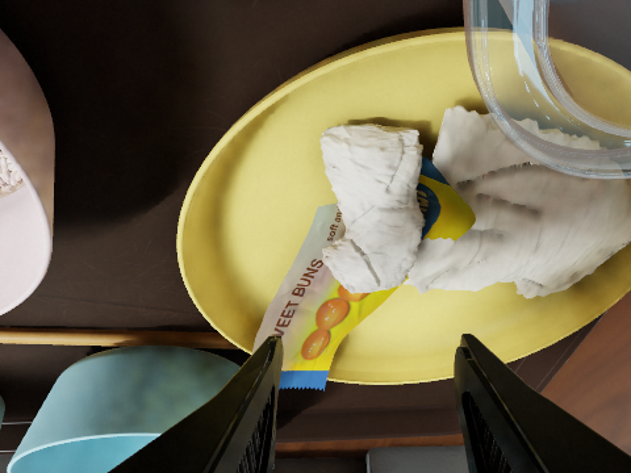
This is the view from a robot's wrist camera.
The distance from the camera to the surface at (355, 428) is 34 cm.
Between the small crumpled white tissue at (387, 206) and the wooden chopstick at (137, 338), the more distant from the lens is the wooden chopstick.
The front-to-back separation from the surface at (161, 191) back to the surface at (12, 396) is 11 cm.
